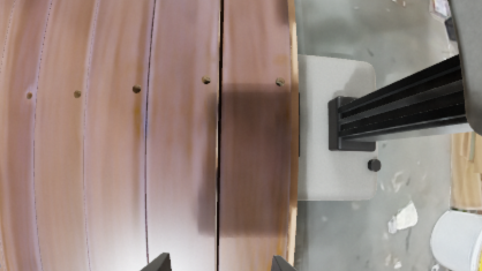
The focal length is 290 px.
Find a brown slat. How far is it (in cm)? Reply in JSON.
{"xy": [251, 4], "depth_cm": 15.5}
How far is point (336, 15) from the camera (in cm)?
102.0
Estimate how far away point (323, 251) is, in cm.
106.4
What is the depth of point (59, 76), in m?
0.157
